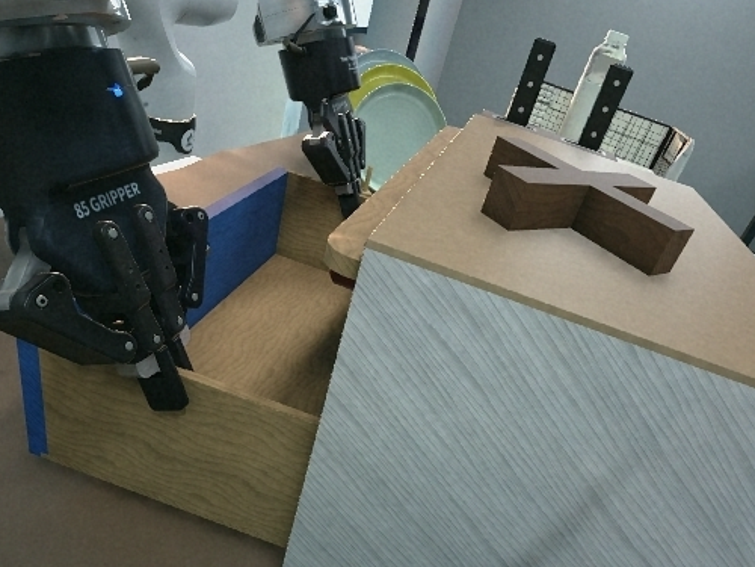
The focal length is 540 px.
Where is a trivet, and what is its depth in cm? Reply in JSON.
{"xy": [637, 239], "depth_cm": 27.5}
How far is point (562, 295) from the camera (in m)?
0.22
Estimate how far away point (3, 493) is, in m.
0.34
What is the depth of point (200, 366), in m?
0.45
